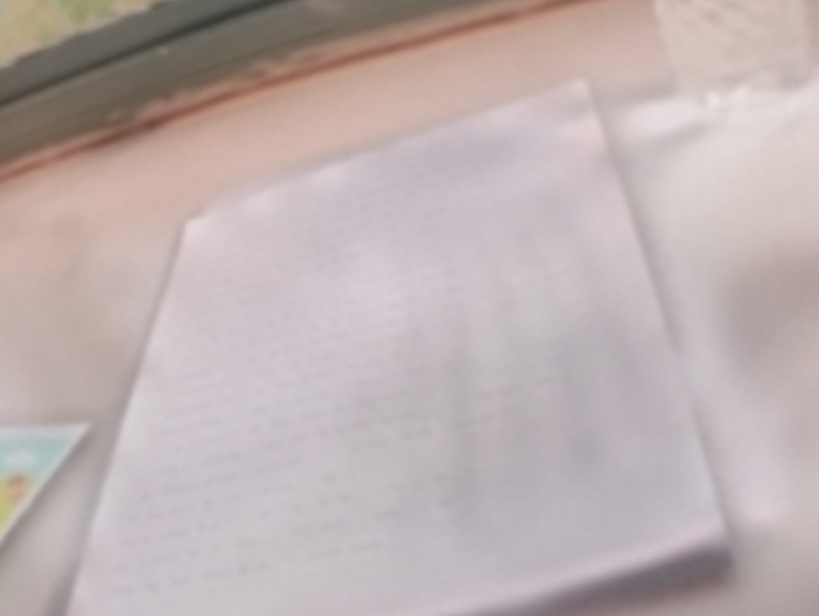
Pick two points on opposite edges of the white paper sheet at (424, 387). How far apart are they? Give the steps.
True size ≈ 19.7 cm
Opposite edges: (108, 475), (664, 321)
Size in the image = √((664 − 108)² + (475 − 321)²) = 577 px
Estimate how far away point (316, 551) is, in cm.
28.5
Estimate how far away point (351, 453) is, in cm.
31.5
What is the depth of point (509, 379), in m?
0.319
